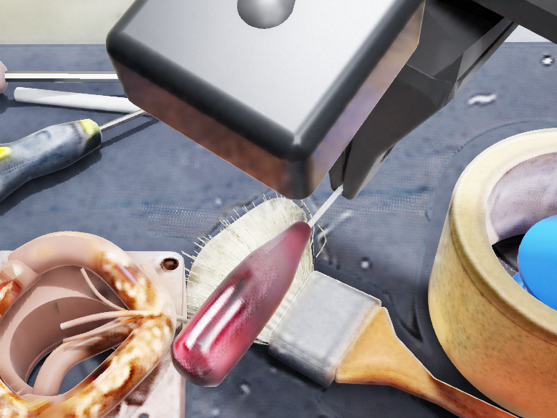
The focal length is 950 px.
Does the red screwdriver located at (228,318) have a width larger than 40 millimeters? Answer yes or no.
no

